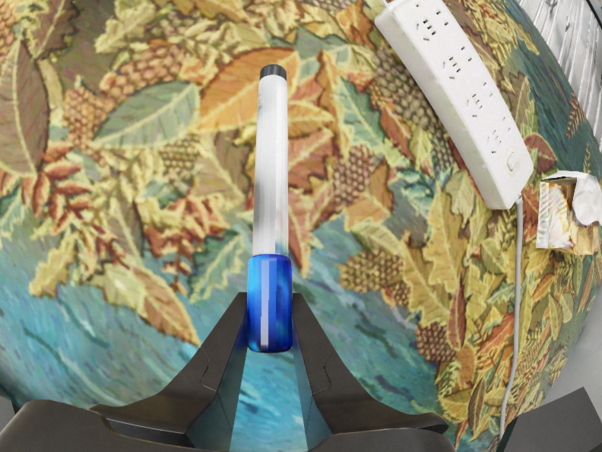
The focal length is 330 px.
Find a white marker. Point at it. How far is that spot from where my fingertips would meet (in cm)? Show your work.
Where the fingertips would meet: at (267, 300), depth ≈ 13.1 cm
White marker: at (273, 239), depth ≈ 12.5 cm
Ahead = object depth - fingertip depth = 12.5 - 13.1 = -0.6 cm
Right of the fingertips ≈ 0.3 cm
Down from the fingertips ≈ -2.7 cm
Distance = sqrt(ahead^2 + right^2 + down^2) = sqrt((-0.6)^2 + 0.3^2 + (-2.7)^2) = 2.8 cm
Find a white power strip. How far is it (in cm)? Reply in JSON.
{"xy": [413, 28], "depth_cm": 25.3}
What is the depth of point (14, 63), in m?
0.189
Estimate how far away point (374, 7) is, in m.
0.275
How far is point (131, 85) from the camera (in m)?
0.217
